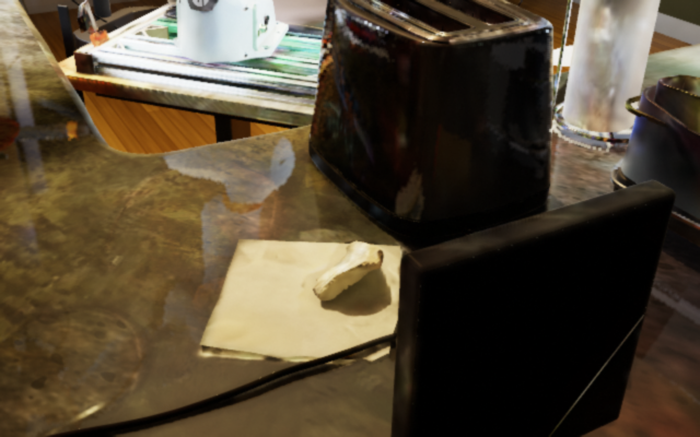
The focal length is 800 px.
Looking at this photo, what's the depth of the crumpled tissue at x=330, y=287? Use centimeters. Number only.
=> 64.3
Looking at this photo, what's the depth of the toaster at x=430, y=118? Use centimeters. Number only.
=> 68.4
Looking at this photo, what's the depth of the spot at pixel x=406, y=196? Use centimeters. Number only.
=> 72.1
